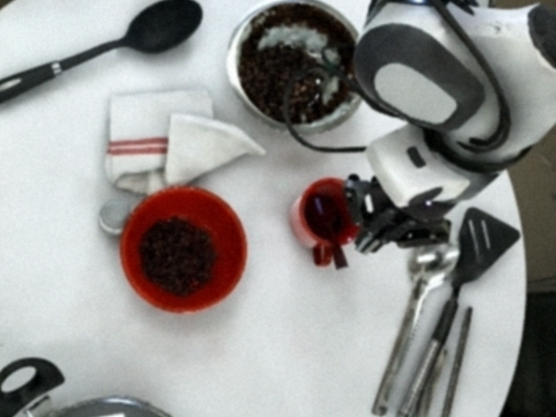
Q: Now find how far the steel bowl @ (315,26) is from the red bowl @ (224,267).
A: 370 mm.
Q: Now find how far the white towel @ (141,159) is from the spatula @ (414,393).
A: 486 mm.
Q: Now find how far the surface at (460,292) is from the surface at (15,197).
A: 639 mm.
